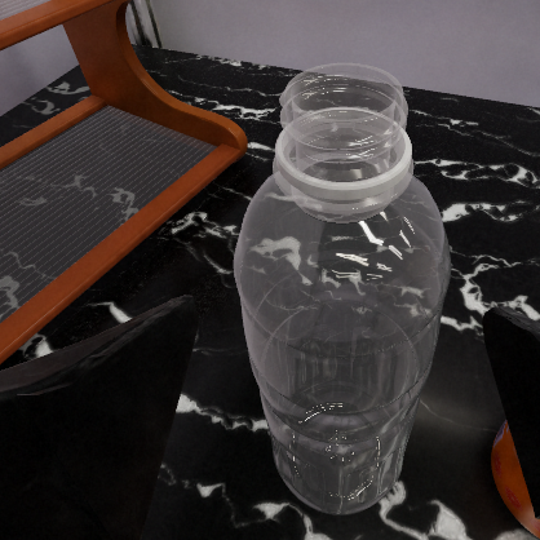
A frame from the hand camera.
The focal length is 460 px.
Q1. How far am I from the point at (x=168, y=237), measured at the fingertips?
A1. 25.1 centimetres.

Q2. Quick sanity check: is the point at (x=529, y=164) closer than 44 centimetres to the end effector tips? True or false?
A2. True.

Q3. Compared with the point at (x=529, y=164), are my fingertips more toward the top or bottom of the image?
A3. Bottom.

